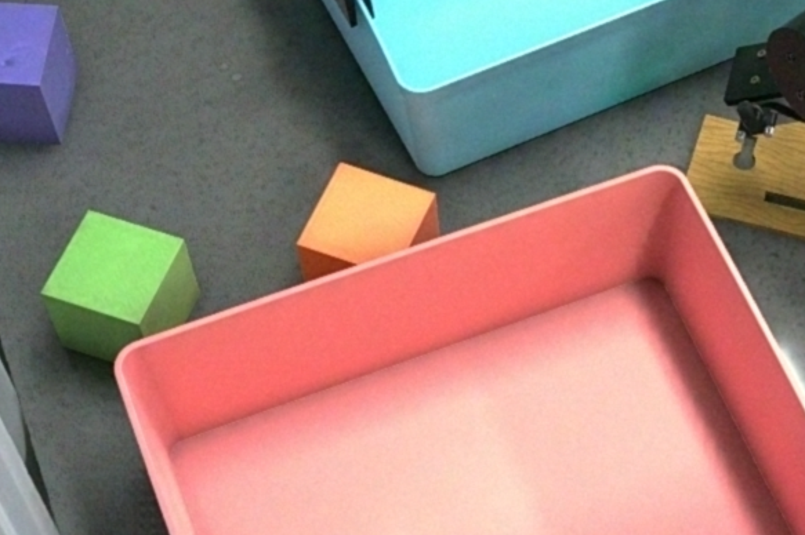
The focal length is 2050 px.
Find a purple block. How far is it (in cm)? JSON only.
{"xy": [28, 88], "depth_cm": 122.8}
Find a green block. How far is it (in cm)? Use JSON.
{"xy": [156, 286], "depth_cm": 116.1}
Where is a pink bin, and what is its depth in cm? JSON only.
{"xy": [450, 437], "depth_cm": 118.3}
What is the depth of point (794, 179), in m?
1.280
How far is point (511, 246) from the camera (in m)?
1.159
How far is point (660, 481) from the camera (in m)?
1.174
